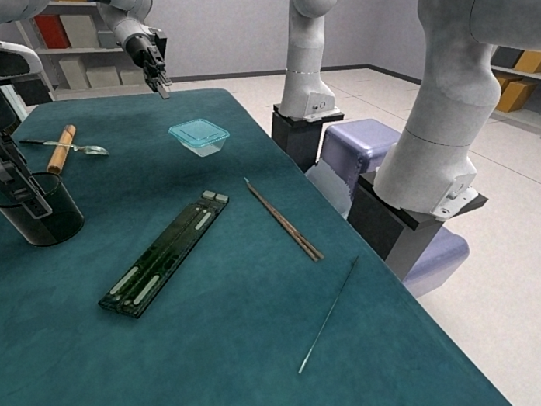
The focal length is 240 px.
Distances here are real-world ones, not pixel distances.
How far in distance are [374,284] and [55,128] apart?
0.96 meters

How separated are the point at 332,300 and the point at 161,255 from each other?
27.2 centimetres

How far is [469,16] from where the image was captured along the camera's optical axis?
325 millimetres

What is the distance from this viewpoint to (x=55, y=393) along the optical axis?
26.0 centimetres

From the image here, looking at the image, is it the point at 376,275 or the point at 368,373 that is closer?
the point at 368,373

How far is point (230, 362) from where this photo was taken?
291 millimetres

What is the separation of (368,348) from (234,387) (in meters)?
0.17

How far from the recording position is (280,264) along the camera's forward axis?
39.9 cm

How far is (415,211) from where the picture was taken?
0.48m

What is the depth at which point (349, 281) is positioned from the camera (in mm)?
382

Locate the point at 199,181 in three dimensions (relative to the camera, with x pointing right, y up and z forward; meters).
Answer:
(-0.164, 0.051, 0.560)

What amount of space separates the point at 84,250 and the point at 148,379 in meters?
0.25

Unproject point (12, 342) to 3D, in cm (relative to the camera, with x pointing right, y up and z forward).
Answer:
(-31.5, -17.0, 29.4)

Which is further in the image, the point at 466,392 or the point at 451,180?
the point at 451,180

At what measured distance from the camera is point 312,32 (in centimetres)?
70.8

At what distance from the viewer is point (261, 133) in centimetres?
76.7
